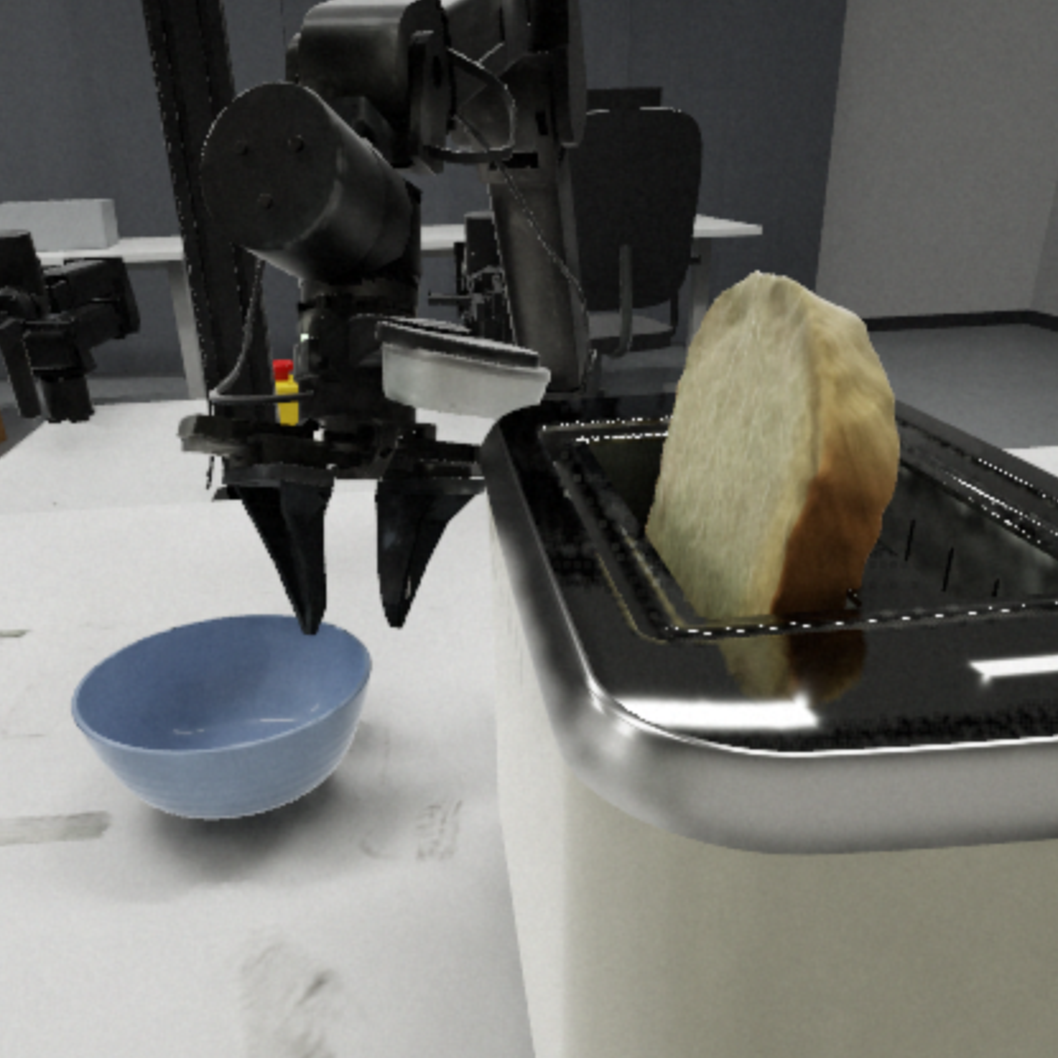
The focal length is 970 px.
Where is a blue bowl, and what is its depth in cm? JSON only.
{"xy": [192, 722], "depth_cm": 49.7}
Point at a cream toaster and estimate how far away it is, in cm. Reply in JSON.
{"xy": [822, 1036], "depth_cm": 17.1}
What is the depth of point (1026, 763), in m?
0.150
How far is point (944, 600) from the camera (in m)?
0.200
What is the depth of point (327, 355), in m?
0.429
